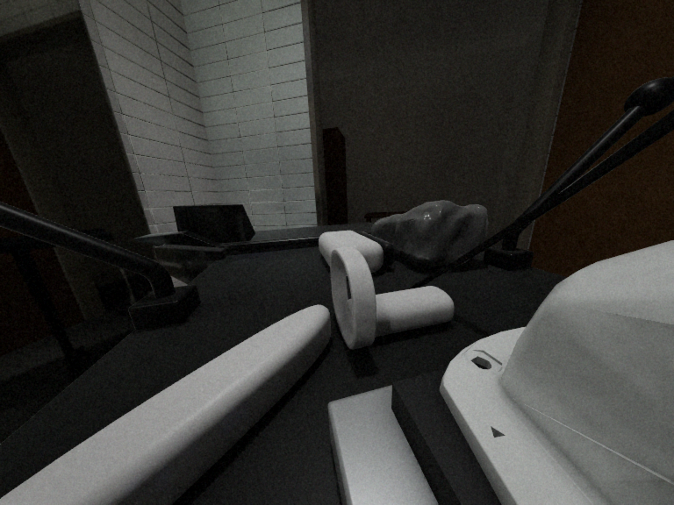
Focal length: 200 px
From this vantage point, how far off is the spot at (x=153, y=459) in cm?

Approx. 8.3 cm.

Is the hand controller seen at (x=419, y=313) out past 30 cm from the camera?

No.

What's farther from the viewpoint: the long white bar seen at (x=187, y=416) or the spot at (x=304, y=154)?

The spot at (x=304, y=154).

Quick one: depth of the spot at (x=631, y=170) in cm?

Approx. 60.0 cm.

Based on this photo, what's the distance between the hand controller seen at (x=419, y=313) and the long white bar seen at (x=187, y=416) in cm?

Approx. 17.8 cm.

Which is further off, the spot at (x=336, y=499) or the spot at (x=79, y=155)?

The spot at (x=79, y=155).

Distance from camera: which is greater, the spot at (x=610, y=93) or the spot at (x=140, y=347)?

The spot at (x=610, y=93).

